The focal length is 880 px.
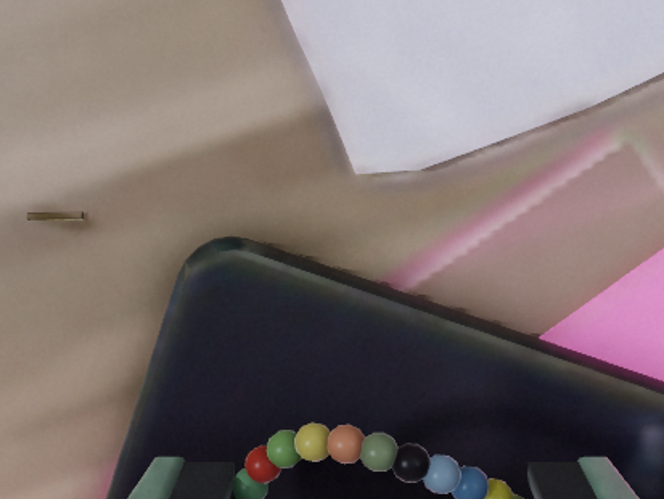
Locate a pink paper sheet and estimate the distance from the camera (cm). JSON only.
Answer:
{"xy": [629, 324], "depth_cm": 15.7}

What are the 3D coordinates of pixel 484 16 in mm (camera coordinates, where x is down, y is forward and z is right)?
(-38, 144, 25)

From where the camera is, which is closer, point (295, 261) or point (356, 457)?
point (356, 457)

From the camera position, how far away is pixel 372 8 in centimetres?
14.4

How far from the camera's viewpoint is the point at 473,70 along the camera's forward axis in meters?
0.146

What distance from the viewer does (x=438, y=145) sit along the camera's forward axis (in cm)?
15.0

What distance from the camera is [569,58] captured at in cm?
14.6

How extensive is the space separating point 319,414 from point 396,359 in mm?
17

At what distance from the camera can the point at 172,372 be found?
0.510 feet

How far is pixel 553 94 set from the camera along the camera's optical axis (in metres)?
0.147

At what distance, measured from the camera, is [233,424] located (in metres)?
0.157

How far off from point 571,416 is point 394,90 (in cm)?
6.5

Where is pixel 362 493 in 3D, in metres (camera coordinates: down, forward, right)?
(0.044, 0.159, 0.006)

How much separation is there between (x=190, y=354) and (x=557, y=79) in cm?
7.8

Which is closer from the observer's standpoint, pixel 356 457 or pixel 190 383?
pixel 356 457

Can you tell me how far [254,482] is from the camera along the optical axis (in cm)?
12.7

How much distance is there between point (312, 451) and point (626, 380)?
63 millimetres
